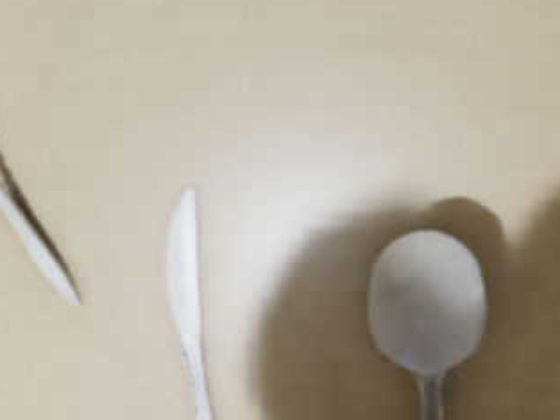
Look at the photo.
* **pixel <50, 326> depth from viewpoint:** 24.1 centimeters
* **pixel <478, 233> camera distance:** 17.4 centimeters
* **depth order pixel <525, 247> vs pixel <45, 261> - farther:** pixel <45, 261>
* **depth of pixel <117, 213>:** 21.9 centimeters
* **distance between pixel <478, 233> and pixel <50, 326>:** 20.5 centimeters
